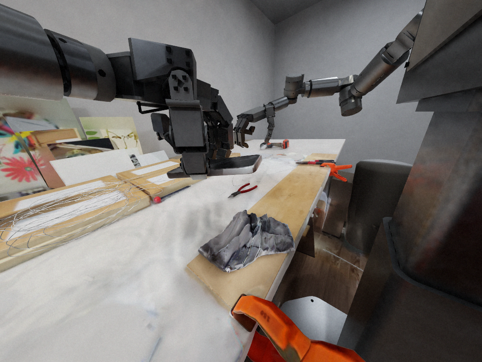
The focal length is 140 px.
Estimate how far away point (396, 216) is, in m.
0.224
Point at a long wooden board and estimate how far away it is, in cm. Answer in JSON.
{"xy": [308, 181], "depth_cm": 56.2}
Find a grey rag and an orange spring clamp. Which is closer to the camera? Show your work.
Grey rag: at (240, 236), depth ~ 27.3 cm
Orange spring clamp: at (333, 171), depth ~ 68.0 cm
Depths: 27.3 < 68.0
Answer: grey rag
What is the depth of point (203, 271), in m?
0.252
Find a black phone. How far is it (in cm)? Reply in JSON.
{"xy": [225, 169], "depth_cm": 20.7}
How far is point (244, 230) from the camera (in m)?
0.278
